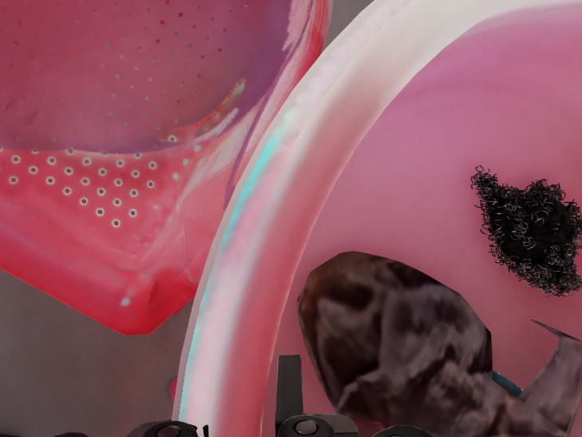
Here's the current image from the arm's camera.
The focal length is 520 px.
What depth would a depth sensor at the camera report for point (259,155) (inches)? Use a full sentence.

Measured from the camera, point (259,155) is 5 inches away.

What depth would a depth sensor at the camera report for the brown rag near (351,330) (inches)? Use a full sentence.

Measured from the camera, the brown rag near (351,330) is 9 inches away.

What depth would a depth sensor at the camera report for point (551,372) (inches)? Use a full sentence.

Measured from the camera, point (551,372) is 10 inches away.

What depth would a depth sensor at the camera report for the pink plastic armchair near (167,239) (inches)? Use a full sentence.

Measured from the camera, the pink plastic armchair near (167,239) is 18 inches away.

What depth would a depth sensor at the camera report for point (277,381) (inches)? Use a full sentence.

Measured from the camera, point (277,381) is 5 inches away.

